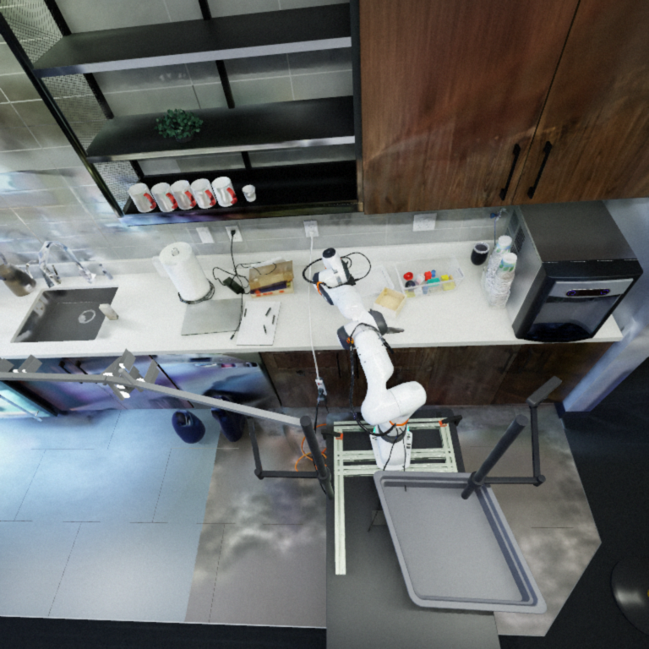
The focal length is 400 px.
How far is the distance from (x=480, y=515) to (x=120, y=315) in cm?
210.0

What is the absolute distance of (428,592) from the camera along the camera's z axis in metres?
1.423

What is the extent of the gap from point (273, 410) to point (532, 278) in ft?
6.029

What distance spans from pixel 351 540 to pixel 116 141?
1.847 m

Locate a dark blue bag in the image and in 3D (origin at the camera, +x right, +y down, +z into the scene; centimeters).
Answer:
[192,429], at (-83.5, 66.4, 250.8)

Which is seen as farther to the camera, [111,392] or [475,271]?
[111,392]

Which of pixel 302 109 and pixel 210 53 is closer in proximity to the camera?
pixel 210 53

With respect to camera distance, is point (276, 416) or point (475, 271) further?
point (475, 271)

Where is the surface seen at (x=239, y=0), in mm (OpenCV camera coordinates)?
(-296, -1131, 1386)

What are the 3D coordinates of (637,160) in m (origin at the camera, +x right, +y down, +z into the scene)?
(1.152, -0.602, 1.462)

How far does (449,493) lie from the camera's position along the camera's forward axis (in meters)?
1.612

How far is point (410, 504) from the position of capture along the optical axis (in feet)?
5.249

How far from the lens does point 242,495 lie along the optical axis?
2.472 metres

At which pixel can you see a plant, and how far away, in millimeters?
[178,131], 1463 millimeters

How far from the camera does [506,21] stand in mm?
1133

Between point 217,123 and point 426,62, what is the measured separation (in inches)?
32.62

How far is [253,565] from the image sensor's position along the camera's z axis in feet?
7.350

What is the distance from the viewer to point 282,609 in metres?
2.106

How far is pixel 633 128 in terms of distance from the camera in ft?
4.481
